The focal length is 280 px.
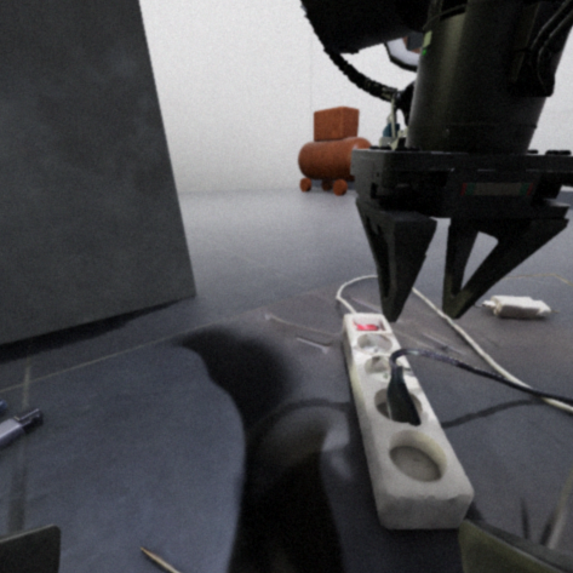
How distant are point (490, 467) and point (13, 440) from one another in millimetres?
398

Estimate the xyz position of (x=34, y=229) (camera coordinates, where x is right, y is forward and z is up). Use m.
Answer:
(-0.300, 0.391, 0.058)

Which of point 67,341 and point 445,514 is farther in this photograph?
point 67,341

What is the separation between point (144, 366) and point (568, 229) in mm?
1508

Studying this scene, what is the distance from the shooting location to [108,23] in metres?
0.386

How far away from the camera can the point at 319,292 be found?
0.525 meters

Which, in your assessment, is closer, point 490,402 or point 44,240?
point 490,402

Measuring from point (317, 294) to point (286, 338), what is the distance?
0.156 metres

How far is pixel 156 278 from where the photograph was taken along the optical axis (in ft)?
1.587

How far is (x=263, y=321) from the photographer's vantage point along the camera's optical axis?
429mm

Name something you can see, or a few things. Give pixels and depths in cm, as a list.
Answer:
- black plug [400,397]: 19.8 cm
- white charger [532,310]: 39.0 cm

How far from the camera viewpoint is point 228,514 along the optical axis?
0.583 ft

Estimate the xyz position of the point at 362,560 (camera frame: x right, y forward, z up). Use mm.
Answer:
(48, 145, -169)

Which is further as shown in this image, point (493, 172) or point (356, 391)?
point (356, 391)

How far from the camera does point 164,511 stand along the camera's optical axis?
184 mm

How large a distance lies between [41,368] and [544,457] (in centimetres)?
51.7

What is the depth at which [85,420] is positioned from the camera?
0.876 ft

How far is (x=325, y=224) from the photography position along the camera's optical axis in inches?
46.26
